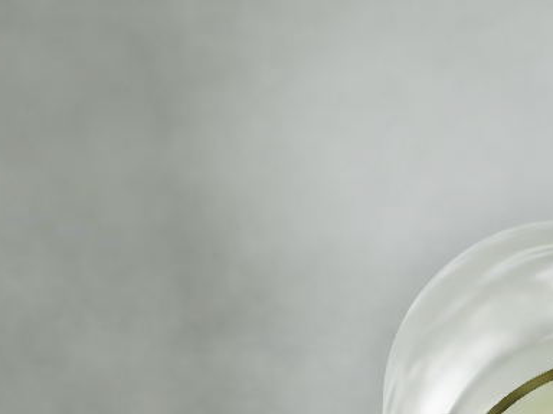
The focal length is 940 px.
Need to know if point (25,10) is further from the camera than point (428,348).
yep
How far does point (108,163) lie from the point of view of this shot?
approx. 239 mm
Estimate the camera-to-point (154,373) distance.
approx. 248 mm
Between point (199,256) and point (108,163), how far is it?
approx. 32 mm
